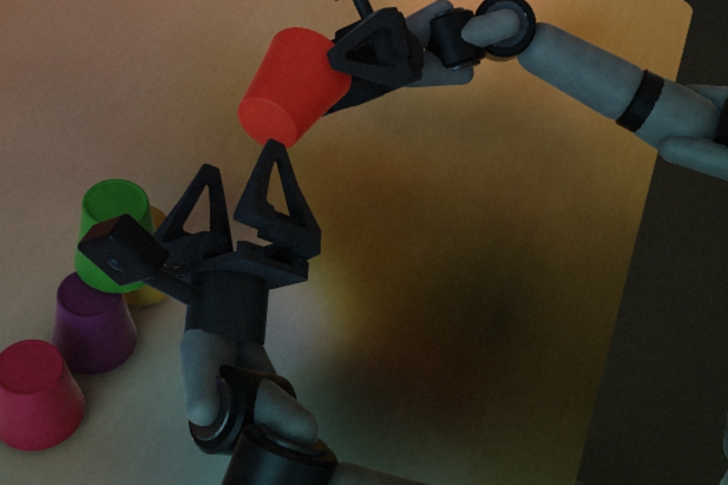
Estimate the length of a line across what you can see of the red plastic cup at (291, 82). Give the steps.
Physical size ~ 10.3 cm
Opposite edges: (244, 130), (332, 42)
Size in the image = sqrt((332 - 244)**2 + (130 - 42)**2) = 124 px
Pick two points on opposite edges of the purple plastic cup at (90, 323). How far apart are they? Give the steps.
Physical size ~ 7.9 cm
Opposite edges: (54, 319), (136, 330)
Size in the image = sqrt((136 - 54)**2 + (330 - 319)**2) = 83 px
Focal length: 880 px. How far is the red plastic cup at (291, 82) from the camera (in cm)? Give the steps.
Depth = focal length * physical size / size in the image = 880 * 10.3 / 124 = 73.1 cm
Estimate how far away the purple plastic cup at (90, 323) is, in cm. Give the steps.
Depth = focal length * physical size / size in the image = 880 * 7.9 / 83 = 83.8 cm
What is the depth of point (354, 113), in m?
1.11
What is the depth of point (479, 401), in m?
0.90
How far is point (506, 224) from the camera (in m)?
1.06
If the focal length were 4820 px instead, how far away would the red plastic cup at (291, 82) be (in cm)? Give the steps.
Depth = focal length * physical size / size in the image = 4820 * 10.3 / 124 = 400.4 cm
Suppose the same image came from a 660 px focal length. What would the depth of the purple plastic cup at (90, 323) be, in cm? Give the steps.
Depth = focal length * physical size / size in the image = 660 * 7.9 / 83 = 62.8 cm
